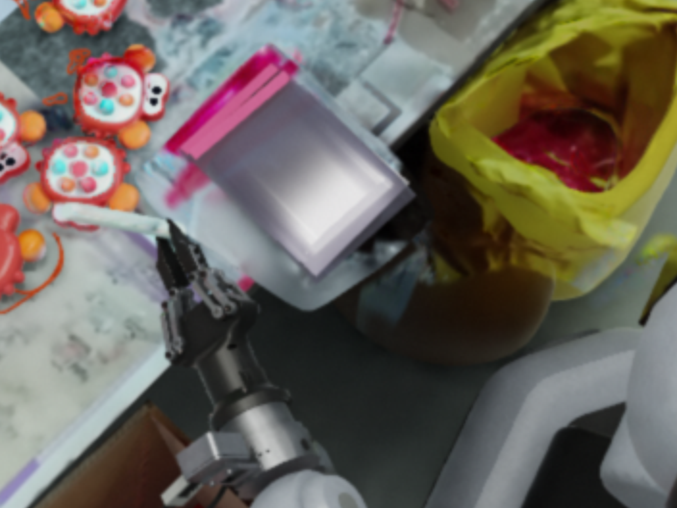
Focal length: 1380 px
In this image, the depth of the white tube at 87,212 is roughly 1.13 metres.
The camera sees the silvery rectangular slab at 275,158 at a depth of 1.34 metres.
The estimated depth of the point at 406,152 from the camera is 1.81 metres.
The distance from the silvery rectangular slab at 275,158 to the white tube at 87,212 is 0.26 metres.
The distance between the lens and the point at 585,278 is 1.92 metres.
